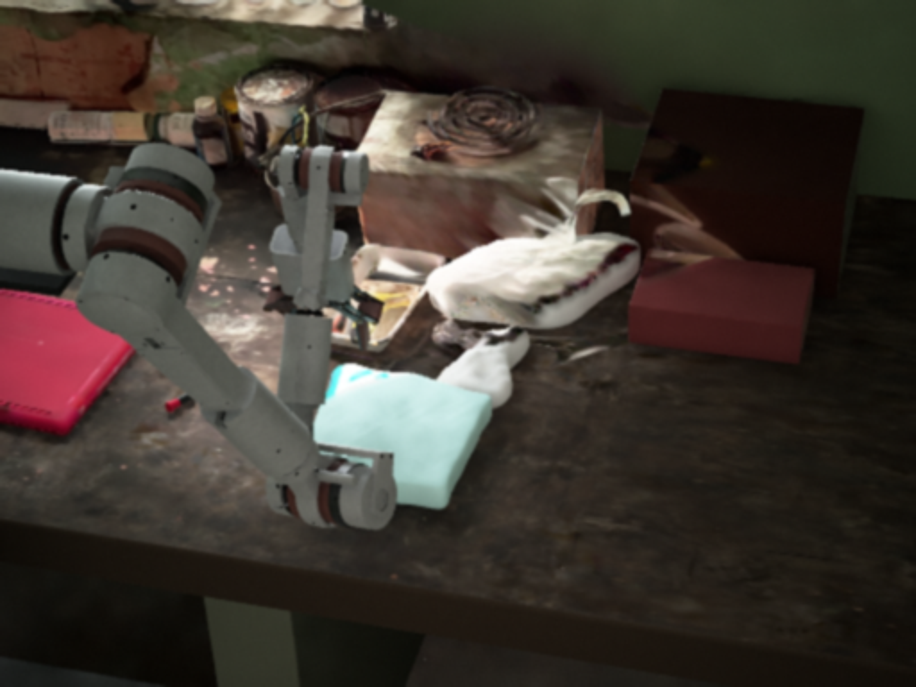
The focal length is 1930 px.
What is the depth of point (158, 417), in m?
2.411
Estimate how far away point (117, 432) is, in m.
2.392
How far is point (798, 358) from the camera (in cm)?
244.1
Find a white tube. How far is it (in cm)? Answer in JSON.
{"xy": [77, 120], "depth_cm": 292.5}
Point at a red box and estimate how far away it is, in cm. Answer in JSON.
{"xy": [720, 301], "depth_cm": 246.1}
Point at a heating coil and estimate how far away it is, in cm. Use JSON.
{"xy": [485, 90], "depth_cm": 270.3}
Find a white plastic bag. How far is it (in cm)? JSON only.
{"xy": [555, 283], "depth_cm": 250.0}
